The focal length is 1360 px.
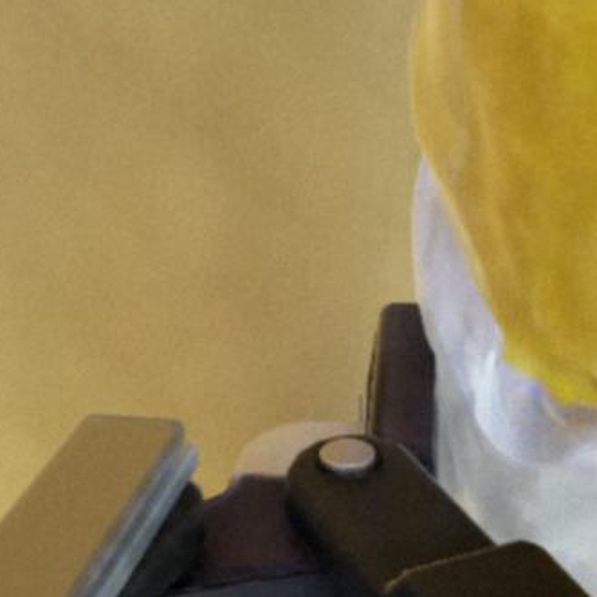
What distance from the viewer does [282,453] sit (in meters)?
0.132

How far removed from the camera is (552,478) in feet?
0.446

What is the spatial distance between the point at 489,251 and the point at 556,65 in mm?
27

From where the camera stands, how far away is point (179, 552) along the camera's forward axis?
0.365ft

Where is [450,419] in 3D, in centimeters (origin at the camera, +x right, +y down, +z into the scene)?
(1.6, 1.3, 14.6)

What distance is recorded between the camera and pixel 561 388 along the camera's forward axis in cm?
12.5

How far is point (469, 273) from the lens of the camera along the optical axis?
133mm

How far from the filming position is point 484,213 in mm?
119

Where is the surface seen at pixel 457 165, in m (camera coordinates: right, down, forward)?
(0.014, -0.012, 0.121)

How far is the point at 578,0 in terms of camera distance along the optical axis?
93mm

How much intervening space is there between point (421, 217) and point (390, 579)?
0.054 metres

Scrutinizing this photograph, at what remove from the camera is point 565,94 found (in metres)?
0.099

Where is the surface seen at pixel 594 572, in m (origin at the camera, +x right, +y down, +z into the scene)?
(0.033, 0.031, 0.152)

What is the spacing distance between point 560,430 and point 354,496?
2.6cm

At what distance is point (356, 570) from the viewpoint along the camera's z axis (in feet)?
0.346
